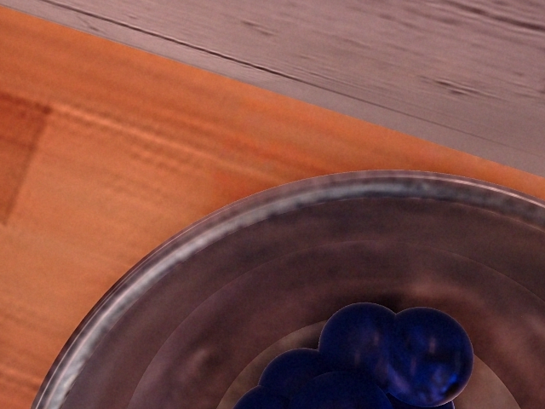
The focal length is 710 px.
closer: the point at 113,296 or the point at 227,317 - the point at 113,296
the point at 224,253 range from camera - 12.0 centimetres
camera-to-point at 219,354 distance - 15.1 centimetres
